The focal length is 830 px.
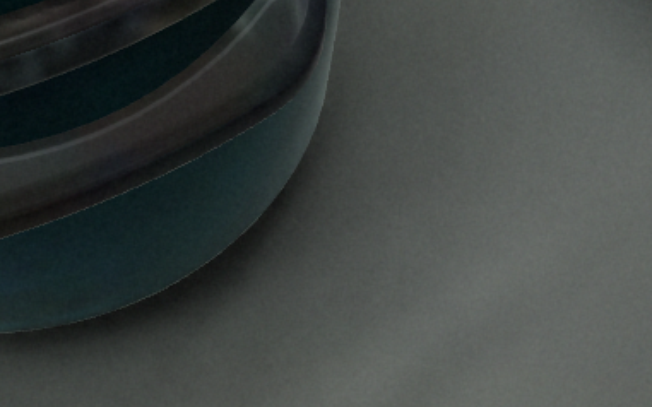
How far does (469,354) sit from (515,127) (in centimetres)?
4.5

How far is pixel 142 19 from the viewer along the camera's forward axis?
67 millimetres

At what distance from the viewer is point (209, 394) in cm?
12.9

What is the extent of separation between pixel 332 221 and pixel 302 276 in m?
0.011

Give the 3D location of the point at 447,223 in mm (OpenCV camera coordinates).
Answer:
(21, 3, 145)

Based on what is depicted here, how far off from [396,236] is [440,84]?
0.033 m

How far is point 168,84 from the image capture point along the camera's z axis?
0.063 meters

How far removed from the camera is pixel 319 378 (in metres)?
0.131

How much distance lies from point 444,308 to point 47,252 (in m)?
0.066

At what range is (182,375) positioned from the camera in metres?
0.131

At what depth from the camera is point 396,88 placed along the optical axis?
0.157 m

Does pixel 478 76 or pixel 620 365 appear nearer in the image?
pixel 620 365

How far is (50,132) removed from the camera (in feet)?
0.261

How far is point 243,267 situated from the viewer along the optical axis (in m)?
0.139

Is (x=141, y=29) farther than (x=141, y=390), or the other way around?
(x=141, y=390)

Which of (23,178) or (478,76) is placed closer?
(23,178)

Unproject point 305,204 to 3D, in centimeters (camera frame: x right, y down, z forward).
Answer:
(-0.4, 0.0, 14.5)

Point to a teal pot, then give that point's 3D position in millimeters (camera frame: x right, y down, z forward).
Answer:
(195, 77), at (-10, -10, 63)
